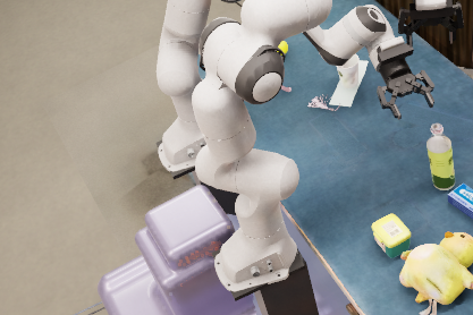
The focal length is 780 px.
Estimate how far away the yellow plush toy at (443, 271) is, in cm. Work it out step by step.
True span ≈ 14.2 cm
Opposite edges: (427, 243), (457, 295)
Span in pixels = √((457 − 427)² + (295 − 243)²) = 60 px
Distance = focal length × true span / span in pixels = 780 × 14.2 / 60 = 184.6 cm
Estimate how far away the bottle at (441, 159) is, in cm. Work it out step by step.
True span ≈ 5.6 cm
Opposite edges: (430, 161), (452, 158)
Span in pixels = √((452 − 430)² + (161 − 158)²) = 22 px
Distance = focal length × true span / span in pixels = 780 × 5.6 / 22 = 198.5 cm
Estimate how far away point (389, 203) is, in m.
2.108
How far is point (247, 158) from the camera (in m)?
1.774
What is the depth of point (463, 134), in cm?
220.9
